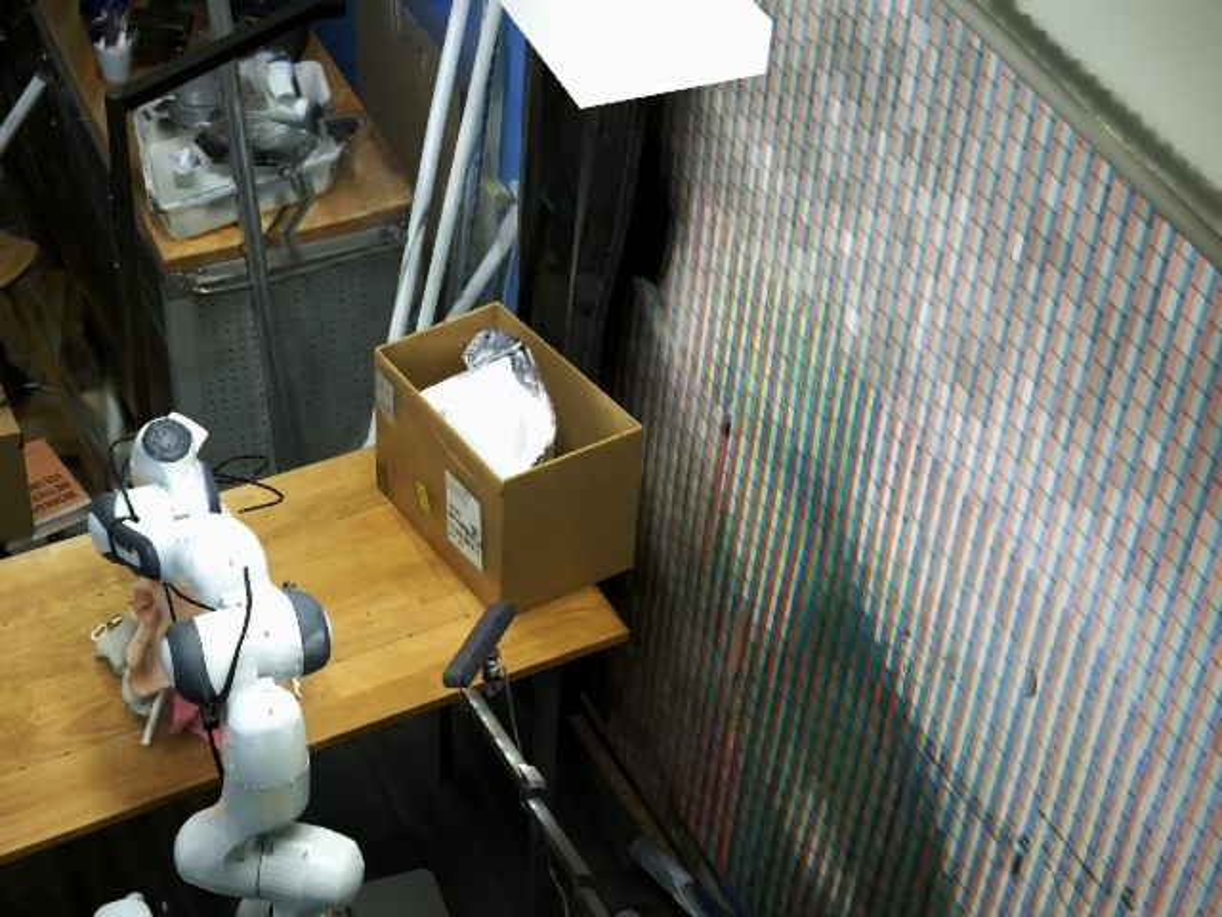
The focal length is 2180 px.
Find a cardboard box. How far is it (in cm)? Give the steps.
Location: (556, 545)
Edges: (402, 338), (615, 574)
Span in pixels = sqrt((615 - 402)**2 + (574 - 338)**2) = 318 px
Physical span ~ 53.6 cm
Distance = focal length * physical span / span in pixels = 2180 * 53.6 / 318 = 367.4 cm
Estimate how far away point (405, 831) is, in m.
4.370
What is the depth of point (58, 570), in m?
3.645
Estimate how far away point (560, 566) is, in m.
3.615
